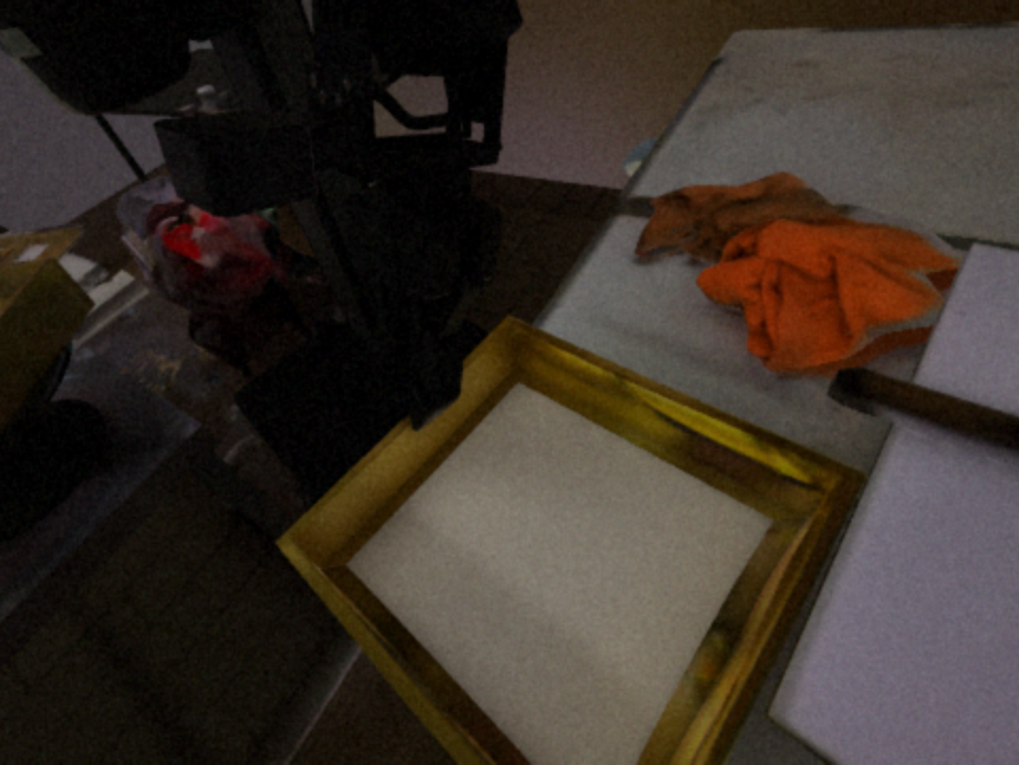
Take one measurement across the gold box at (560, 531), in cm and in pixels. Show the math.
Physical size ≈ 26.3 cm
Edges: (450, 756), (638, 374)
Apparent size = sqrt((638 - 450)^2 + (756 - 374)^2) = 426 px
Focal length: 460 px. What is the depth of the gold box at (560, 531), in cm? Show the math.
Depth = focal length * physical size / apparent size = 460 * 26.3 / 426 = 28.4 cm
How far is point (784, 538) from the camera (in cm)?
30.7
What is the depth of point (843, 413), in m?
0.37
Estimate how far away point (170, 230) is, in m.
1.35
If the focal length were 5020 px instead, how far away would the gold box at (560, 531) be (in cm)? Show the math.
Depth = focal length * physical size / apparent size = 5020 * 26.3 / 426 = 309.9 cm
